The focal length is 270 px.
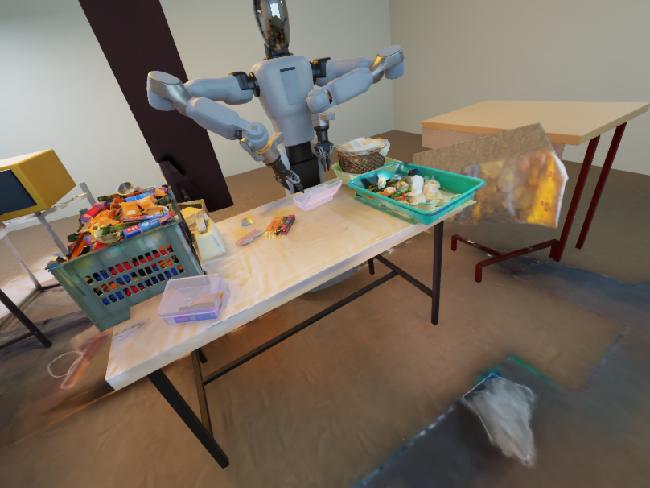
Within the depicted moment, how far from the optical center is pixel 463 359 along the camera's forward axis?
1.288m

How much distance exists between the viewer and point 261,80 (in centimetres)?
111.6

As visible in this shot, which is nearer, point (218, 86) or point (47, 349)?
point (218, 86)

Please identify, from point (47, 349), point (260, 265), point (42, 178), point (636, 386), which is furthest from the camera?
point (47, 349)

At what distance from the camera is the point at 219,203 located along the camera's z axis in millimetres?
2130

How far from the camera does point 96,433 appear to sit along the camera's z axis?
124.1 centimetres

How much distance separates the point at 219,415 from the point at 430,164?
5.768ft

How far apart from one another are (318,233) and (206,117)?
556 mm

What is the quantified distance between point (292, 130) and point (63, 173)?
5.233 ft

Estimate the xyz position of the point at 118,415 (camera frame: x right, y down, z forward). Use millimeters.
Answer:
(-927, 755, 1294)

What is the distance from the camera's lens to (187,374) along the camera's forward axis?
1.416 metres

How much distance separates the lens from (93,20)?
1.362 m

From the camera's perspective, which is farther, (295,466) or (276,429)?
(276,429)

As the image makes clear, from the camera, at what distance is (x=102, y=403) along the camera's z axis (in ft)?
4.432

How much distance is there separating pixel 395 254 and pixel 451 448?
1.139 meters

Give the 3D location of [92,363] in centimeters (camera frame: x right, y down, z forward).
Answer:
(-126.8, 63.8, 154.5)

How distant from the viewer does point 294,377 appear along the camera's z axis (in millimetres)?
1334
